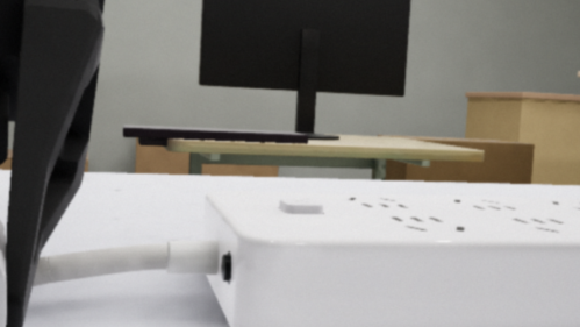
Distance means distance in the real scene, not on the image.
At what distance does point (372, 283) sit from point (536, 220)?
77 mm

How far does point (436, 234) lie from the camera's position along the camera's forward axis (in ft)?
0.60

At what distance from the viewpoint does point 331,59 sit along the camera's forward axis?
73.50 inches

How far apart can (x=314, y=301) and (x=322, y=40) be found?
173.2 centimetres

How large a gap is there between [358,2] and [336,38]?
120 millimetres

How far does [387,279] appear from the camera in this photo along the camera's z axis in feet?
0.56

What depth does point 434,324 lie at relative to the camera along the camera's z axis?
0.577 ft

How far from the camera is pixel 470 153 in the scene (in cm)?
166.8

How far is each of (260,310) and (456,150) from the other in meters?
1.55

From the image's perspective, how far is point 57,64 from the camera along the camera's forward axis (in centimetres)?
16.0

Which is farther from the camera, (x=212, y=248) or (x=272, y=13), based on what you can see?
(x=272, y=13)

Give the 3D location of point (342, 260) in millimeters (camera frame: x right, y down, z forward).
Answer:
(13, 24, 168)

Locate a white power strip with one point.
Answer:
(435, 291)

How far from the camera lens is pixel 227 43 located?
1.79 m

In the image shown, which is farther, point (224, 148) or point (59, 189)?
point (224, 148)

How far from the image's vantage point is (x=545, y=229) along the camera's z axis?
0.20 m

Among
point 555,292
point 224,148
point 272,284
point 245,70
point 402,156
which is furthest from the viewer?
point 245,70

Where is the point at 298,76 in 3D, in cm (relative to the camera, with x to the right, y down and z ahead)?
(2.3, -24.4, 184.6)
